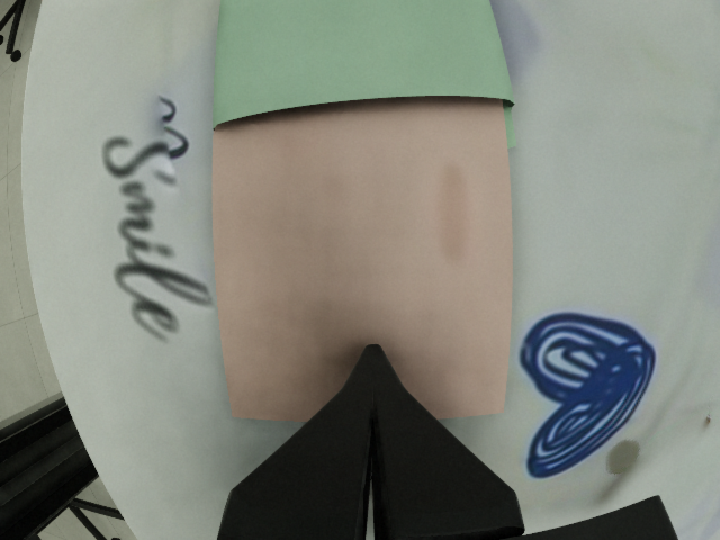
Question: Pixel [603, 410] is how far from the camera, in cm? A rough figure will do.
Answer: Close to 12 cm.

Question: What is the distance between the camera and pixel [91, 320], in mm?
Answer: 124 mm or so.

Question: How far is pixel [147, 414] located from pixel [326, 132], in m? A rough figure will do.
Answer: Approximately 0.14 m.

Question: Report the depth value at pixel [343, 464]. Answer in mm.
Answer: That's 51 mm.

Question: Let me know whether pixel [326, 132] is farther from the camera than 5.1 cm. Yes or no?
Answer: yes

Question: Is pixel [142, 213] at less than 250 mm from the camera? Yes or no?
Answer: yes

